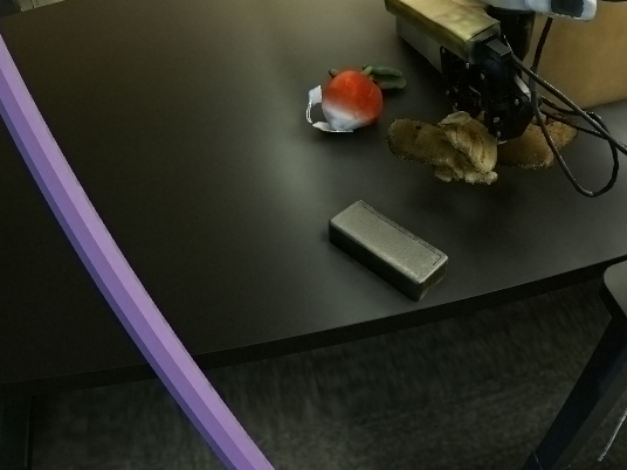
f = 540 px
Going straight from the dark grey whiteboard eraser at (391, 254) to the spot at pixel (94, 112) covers 56.8 centimeters.
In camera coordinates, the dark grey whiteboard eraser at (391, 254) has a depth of 52.8 centimeters.
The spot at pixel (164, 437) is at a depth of 116.9 centimeters.
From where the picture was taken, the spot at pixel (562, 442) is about 61.1 centimeters away.
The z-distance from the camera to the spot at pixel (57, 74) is 93.8 centimeters.
